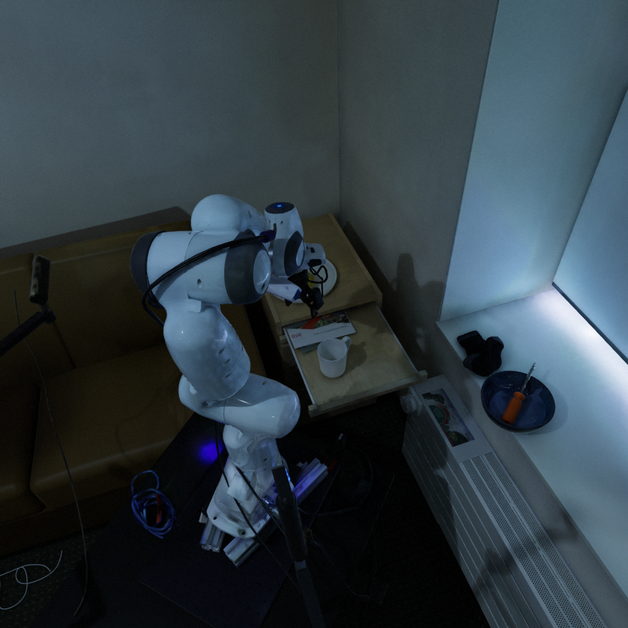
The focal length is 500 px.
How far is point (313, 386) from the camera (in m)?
1.552
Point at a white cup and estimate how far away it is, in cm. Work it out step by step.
Location: (327, 352)
Edge pixels: (333, 338), (338, 376)
Span in the image = √((338 − 333)² + (376 − 338)²) = 38 px
Physical span ≈ 11.8 cm
Depth = focal length × physical span ÷ span in the image = 500 × 11.8 ÷ 38 = 155.3 cm
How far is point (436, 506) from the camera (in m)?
1.710
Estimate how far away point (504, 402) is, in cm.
137.0
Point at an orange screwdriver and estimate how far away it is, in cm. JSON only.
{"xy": [513, 406], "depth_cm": 130.8}
